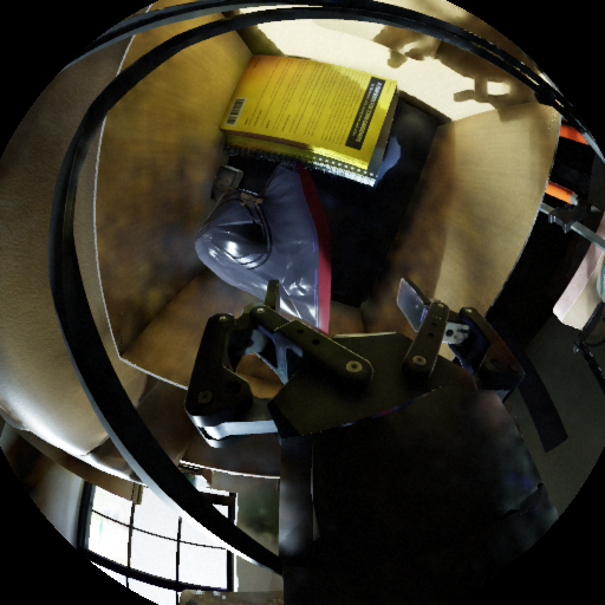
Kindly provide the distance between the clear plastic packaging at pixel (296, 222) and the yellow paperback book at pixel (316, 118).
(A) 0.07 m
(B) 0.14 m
(B) 0.14 m
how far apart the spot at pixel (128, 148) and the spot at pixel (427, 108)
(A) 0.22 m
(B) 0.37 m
(B) 0.37 m
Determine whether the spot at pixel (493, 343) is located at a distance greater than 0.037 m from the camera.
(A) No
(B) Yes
(B) Yes
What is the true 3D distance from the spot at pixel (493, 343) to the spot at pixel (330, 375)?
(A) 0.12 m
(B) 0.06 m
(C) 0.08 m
(C) 0.08 m
